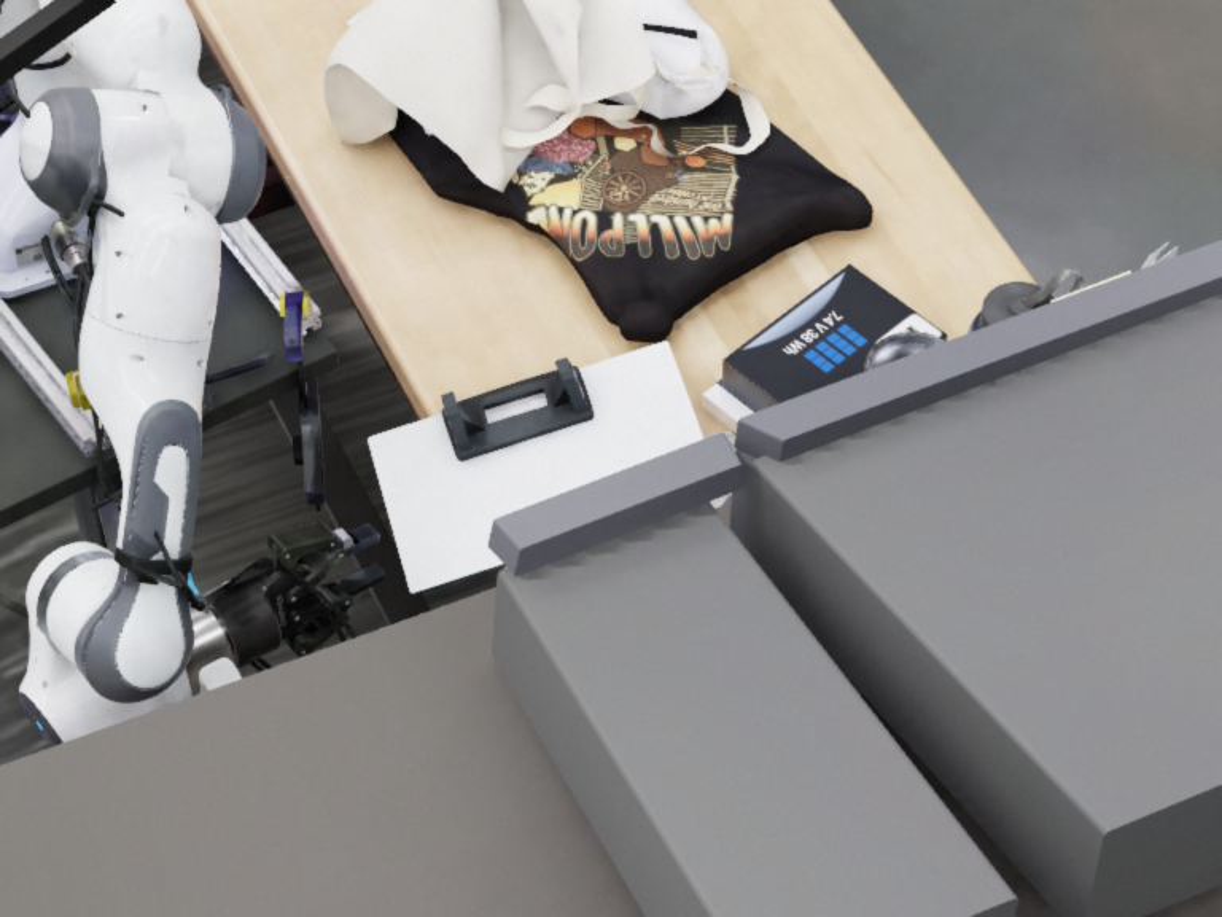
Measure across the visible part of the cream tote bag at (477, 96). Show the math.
Actual size: about 32.3 cm
Opposite edges: (324, 96), (647, 96)
Size in pixels = 647 - 324 = 323 px
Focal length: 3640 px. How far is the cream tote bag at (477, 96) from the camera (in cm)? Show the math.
Depth = focal length * actual size / size in pixels = 3640 * 32.3 / 323 = 364.0 cm
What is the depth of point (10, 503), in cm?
338.3
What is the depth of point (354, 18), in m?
3.79
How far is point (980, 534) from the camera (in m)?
2.06
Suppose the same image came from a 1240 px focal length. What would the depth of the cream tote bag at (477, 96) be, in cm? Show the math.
Depth = focal length * actual size / size in pixels = 1240 * 32.3 / 323 = 124.0 cm
